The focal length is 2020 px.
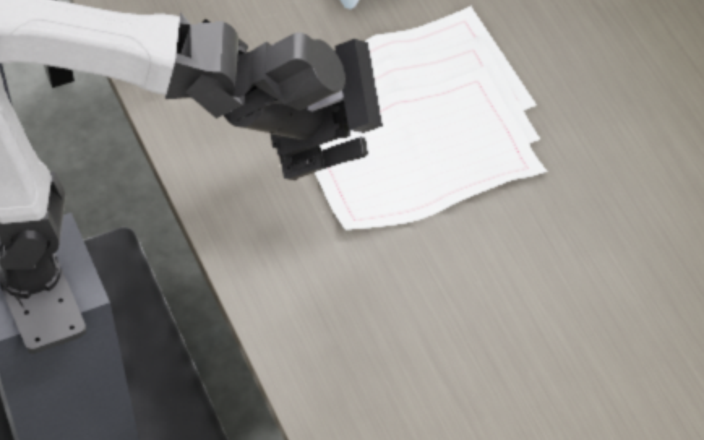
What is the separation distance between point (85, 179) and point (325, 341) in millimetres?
1193

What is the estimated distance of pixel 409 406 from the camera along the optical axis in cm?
217.6

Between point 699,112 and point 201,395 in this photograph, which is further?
point 201,395

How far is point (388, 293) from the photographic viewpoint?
7.442 feet

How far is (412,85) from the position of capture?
8.016ft

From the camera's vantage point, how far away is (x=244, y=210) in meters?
2.35

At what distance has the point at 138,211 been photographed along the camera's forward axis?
3.29 meters

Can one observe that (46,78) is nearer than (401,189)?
No

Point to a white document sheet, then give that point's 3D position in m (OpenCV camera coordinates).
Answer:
(432,34), at (0.100, -0.229, 2.504)

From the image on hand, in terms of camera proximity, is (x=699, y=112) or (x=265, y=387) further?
(x=699, y=112)

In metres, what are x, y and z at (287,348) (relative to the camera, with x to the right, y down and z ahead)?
(-0.071, 0.142, 2.226)

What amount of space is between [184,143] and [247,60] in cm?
41.2

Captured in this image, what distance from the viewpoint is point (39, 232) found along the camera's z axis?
85.84 inches

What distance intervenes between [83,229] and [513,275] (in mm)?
1167

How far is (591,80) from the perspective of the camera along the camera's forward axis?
2.46 m

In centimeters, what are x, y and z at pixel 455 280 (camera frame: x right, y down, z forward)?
(11.7, 6.8, 227.7)

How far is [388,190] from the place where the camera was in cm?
235.0

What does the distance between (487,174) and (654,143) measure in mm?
207
